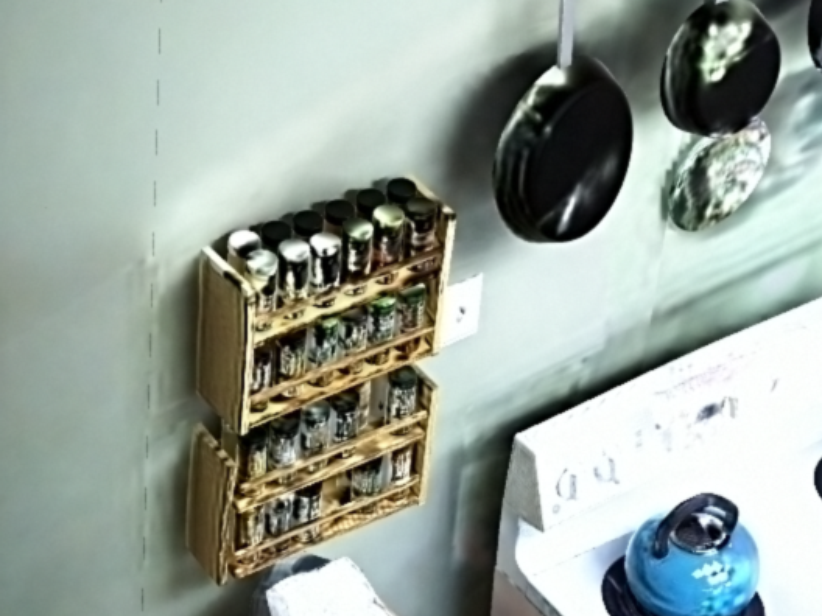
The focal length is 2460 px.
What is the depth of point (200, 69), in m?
2.95
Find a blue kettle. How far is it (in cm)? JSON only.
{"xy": [690, 577], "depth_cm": 359.1}
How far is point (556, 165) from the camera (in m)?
3.24
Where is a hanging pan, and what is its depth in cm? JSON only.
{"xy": [738, 53], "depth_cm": 331.4}
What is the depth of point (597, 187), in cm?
333.1
